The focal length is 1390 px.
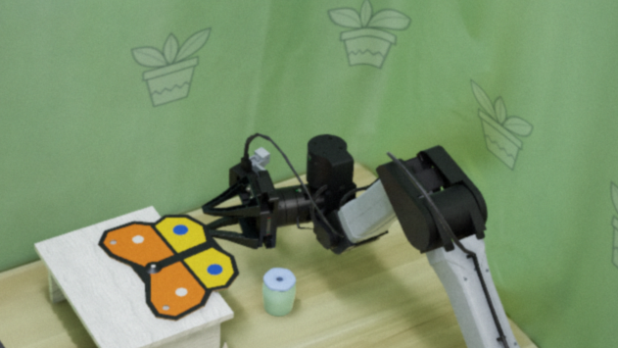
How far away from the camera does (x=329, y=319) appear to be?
2018mm

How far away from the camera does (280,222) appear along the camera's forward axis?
6.528 feet

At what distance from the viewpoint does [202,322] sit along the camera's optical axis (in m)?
1.856

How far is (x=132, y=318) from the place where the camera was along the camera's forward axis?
73.01 inches

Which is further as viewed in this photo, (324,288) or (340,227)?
(324,288)

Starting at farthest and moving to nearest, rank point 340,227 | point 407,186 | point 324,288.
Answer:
1. point 324,288
2. point 340,227
3. point 407,186

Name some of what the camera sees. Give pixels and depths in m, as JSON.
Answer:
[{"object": "small wooden stand", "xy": [92, 276], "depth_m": 1.911}, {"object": "butterfly", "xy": [193, 265], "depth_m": 1.933}, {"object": "green container", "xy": [286, 301], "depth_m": 1.995}]

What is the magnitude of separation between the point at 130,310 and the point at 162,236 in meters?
0.148

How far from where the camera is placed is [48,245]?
195.6cm

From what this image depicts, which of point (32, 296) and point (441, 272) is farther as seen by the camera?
point (32, 296)

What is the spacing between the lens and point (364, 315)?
6.657 feet

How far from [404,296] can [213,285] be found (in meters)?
0.318

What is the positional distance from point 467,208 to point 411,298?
36.2cm

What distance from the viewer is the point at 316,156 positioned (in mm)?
1951

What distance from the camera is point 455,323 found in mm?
2026

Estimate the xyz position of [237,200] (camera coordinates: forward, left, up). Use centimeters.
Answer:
(221.4, 11.4, -4.2)

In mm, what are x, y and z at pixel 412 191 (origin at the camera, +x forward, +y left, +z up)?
(1730, -129, -22)

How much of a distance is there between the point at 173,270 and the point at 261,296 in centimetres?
17.5
